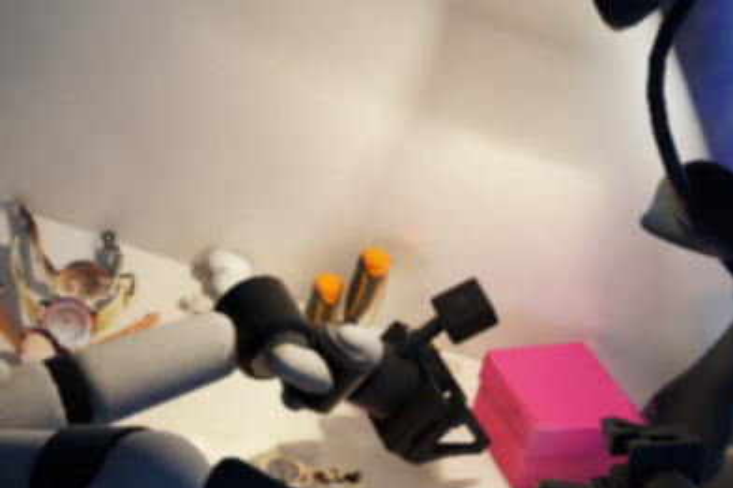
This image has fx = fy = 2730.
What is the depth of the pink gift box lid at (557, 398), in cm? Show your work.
Actual size ≈ 11.3 cm
Endpoints: (523, 348), (595, 454)
Size in the image = √((595 − 523)² + (454 − 348)²) = 128 px
Depth = focal length × actual size ÷ size in the image = 2730 × 11.3 ÷ 128 = 241.0 cm
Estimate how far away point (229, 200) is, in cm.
236.5
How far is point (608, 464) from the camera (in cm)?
229.0
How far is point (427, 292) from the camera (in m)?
2.376
